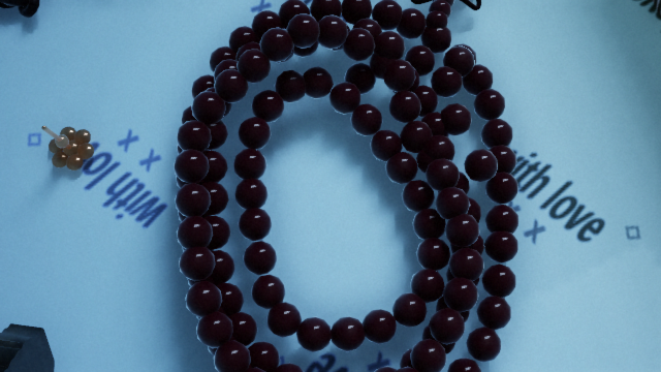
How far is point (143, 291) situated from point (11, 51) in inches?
2.10

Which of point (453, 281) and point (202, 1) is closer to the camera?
point (453, 281)

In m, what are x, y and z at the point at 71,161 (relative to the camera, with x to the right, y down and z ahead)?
(-0.046, -0.004, 0.130)

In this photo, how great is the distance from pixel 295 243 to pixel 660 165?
6.8cm

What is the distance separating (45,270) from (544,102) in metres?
0.10

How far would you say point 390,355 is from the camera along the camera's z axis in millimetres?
124

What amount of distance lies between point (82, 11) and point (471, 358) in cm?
9.7

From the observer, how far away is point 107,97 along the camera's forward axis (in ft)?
0.45

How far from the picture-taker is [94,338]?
0.410 ft

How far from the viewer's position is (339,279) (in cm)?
12.7

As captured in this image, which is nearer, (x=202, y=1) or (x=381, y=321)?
(x=381, y=321)

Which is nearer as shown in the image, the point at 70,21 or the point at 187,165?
the point at 187,165

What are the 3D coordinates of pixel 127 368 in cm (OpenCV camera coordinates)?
(-3.5, 3.1, 12.4)

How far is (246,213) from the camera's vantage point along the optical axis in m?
0.12

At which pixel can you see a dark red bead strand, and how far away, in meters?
(225, 63), 0.125 meters

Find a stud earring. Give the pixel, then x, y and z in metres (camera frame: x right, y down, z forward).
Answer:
(65, 148), at (-0.048, -0.007, 0.131)

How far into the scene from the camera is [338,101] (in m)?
0.13

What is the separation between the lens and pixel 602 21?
0.14m

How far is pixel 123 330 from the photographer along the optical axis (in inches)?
4.94
